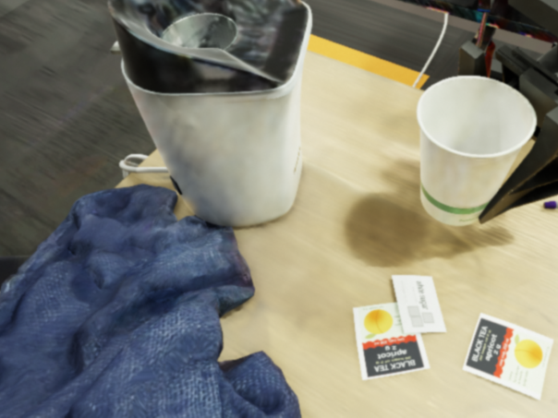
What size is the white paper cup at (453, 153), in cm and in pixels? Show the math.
Physical size ≈ 12.2 cm
Endpoints: (422, 204), (497, 81)
Apparent size = √((497 - 422)² + (204 - 81)²) = 144 px
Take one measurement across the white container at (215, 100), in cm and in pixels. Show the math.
Physical size ≈ 13.4 cm
Endpoints: (135, 100), (300, 100)
Apparent size = 300 - 135 = 165 px
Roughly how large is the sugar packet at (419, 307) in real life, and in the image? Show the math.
Physical size ≈ 5.6 cm
Endpoints: (412, 275), (425, 332)
Apparent size = √((425 - 412)² + (332 - 275)²) = 58 px
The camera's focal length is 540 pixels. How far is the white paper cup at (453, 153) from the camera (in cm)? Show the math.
Distance from the camera = focal length × physical size / apparent size = 540 × 12.2 / 144 = 45.8 cm
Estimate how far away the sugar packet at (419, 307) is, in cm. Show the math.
Distance from the camera = focal length × physical size / apparent size = 540 × 5.6 / 58 = 52.1 cm
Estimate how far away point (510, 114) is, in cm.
43.4
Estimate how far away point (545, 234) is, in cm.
53.0
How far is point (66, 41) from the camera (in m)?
2.003
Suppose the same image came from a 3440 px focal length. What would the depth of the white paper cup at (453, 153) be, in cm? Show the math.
Distance from the camera = focal length × physical size / apparent size = 3440 × 12.2 / 144 = 291.4 cm
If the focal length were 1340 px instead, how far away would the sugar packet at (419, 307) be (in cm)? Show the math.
Distance from the camera = focal length × physical size / apparent size = 1340 × 5.6 / 58 = 129.4 cm
